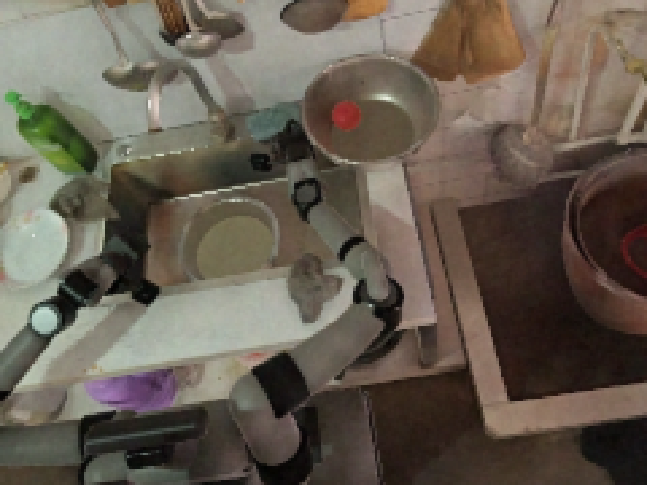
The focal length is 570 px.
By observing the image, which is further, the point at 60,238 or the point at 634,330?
the point at 634,330

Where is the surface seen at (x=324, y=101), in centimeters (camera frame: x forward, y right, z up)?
(131.1, 0.1, 33.3)

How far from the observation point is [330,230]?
3.609ft

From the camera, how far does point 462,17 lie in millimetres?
1168

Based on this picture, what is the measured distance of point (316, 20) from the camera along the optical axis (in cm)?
108.2

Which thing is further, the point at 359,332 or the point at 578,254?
the point at 578,254

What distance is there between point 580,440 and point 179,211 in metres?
1.315

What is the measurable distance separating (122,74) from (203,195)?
0.473 metres

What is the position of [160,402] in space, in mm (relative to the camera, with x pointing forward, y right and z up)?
(1818, -510, -492)

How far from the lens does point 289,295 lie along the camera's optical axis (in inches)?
46.63

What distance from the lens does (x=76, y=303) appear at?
1011 mm

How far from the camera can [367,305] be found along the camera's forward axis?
3.181 feet

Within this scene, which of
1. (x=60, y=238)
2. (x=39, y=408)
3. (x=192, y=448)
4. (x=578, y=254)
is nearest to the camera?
(x=192, y=448)

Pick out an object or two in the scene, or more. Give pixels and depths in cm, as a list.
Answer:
- hanging sieve (305,20): 108.1 cm

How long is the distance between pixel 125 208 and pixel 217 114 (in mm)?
363

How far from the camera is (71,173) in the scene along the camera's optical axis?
1403mm

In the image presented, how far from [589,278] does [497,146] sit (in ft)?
1.409

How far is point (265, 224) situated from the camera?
146.0 cm
